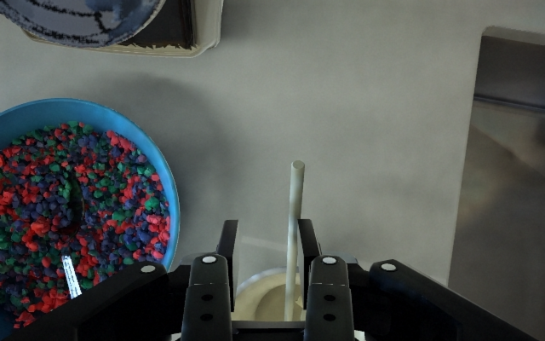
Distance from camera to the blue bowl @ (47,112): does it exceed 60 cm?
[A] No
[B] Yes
A
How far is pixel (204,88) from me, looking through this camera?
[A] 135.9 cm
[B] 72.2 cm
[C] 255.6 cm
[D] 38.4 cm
D
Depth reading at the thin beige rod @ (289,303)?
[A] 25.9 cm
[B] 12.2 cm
A
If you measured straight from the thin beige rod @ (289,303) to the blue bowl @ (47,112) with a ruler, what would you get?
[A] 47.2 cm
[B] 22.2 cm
B
